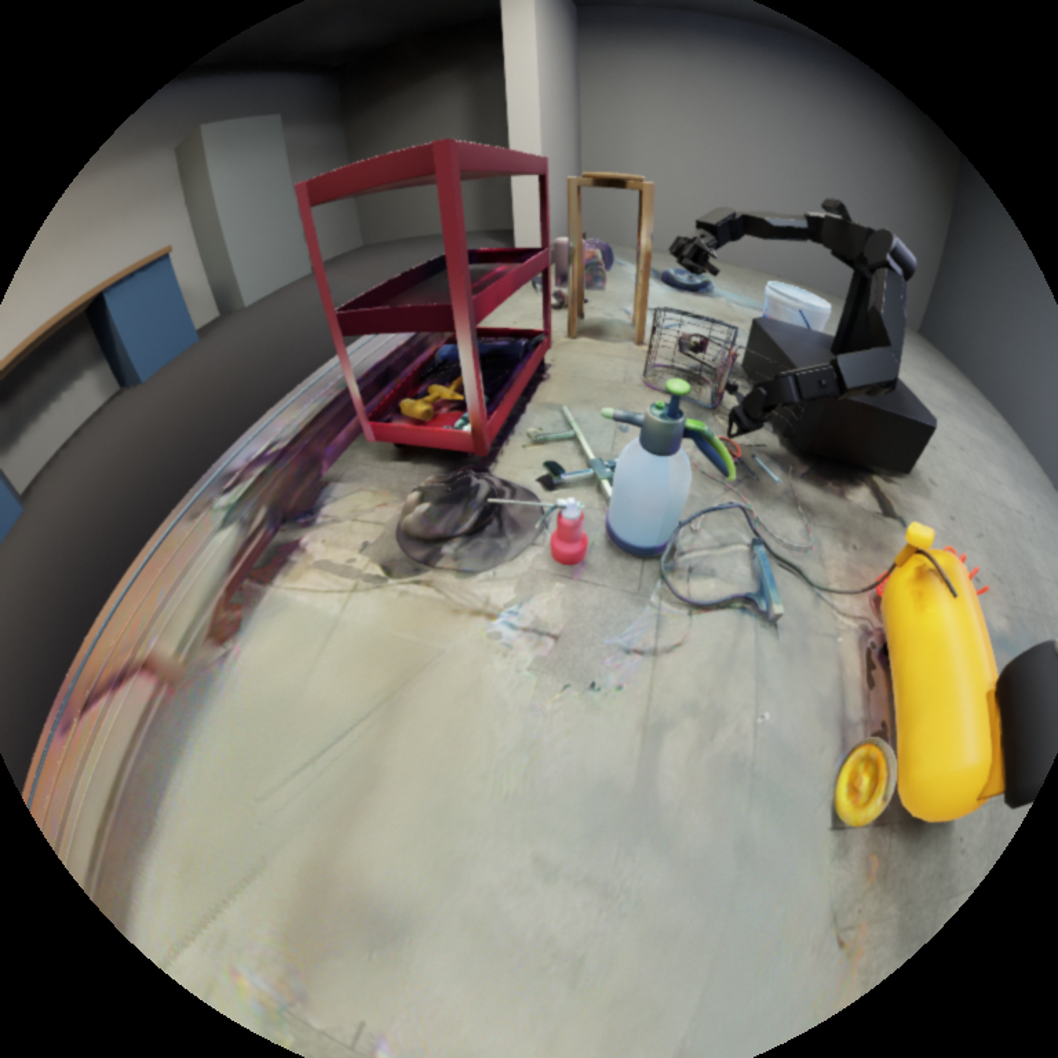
What's the actual width of the pump spray bottle seen at column 638, row 502, in mm? Number only.
Answer: 139
